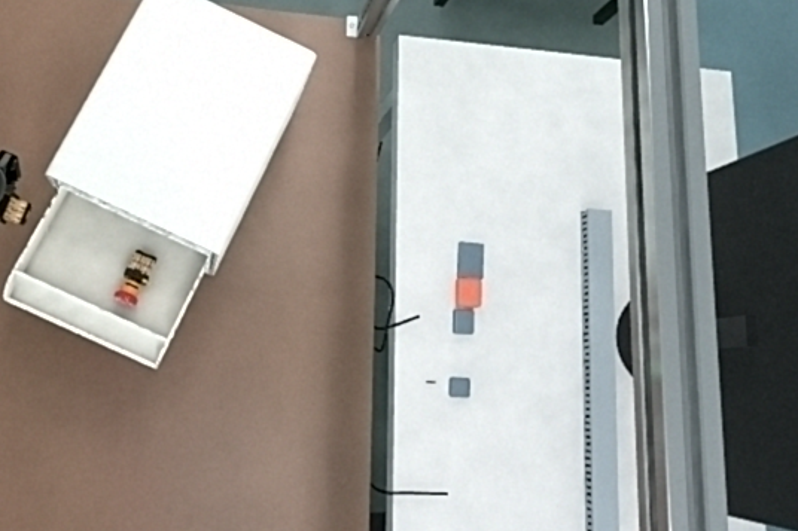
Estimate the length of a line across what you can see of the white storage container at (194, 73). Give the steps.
Real size ~ 56.1 cm
Opposite edges: (77, 332), (232, 13)
Apparent size = sqrt((232 - 77)**2 + (332 - 13)**2) = 355 px
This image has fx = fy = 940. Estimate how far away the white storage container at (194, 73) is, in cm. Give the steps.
Distance from the camera = focal length * real size / apparent size = 940 * 56.1 / 355 = 148.5 cm
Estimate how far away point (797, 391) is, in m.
1.43
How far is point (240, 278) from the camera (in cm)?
169.3
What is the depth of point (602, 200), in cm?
186.8
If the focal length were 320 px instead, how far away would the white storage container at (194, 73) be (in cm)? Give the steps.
Distance from the camera = focal length * real size / apparent size = 320 * 56.1 / 355 = 50.6 cm
